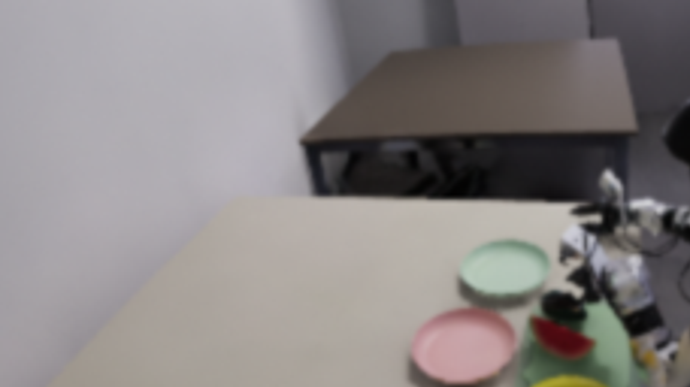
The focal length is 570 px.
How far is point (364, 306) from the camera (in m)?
1.197
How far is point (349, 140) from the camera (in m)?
2.086
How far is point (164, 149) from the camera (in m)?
1.501
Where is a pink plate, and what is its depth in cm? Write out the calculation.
Position in the image: (485, 340)
Edges: (411, 346), (517, 346)
Size in the image = 517 - 411 = 106 px
Physical size: about 19.6 cm
Depth = focal length * physical size / size in the image = 570 * 19.6 / 106 = 105.4 cm
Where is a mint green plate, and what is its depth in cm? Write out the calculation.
Position in the image: (500, 279)
Edges: (460, 269), (550, 269)
Size in the image = 550 - 460 = 90 px
Physical size: about 19.4 cm
Depth = focal length * physical size / size in the image = 570 * 19.4 / 90 = 122.9 cm
